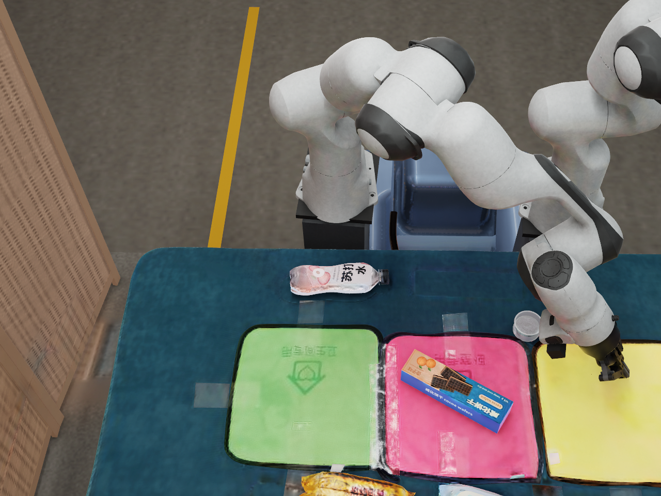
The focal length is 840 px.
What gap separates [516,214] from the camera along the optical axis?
2301 millimetres

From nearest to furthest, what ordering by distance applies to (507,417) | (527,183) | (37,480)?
(527,183) → (507,417) → (37,480)

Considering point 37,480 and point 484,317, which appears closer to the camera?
point 484,317

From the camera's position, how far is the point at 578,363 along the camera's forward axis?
1.643m

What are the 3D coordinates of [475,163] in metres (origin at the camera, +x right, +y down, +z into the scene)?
(0.221, -0.128, 1.271)

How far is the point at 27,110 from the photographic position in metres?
1.965

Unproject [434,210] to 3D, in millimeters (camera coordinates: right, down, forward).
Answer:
(244, -88, 1963)

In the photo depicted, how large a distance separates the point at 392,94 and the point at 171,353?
73.0 cm

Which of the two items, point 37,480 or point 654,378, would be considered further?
point 37,480

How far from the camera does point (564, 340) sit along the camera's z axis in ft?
4.807

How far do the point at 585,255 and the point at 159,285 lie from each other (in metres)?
0.877

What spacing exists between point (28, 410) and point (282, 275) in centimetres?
86.5

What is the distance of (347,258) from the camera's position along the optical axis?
5.925ft

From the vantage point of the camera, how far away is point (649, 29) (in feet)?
3.975

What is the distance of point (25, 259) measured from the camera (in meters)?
2.057

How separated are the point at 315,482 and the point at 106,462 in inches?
15.67

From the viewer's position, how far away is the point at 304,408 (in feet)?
5.265

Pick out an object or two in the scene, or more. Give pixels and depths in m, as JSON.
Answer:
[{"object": "green cloth", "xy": [333, 423], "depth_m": 1.586}]
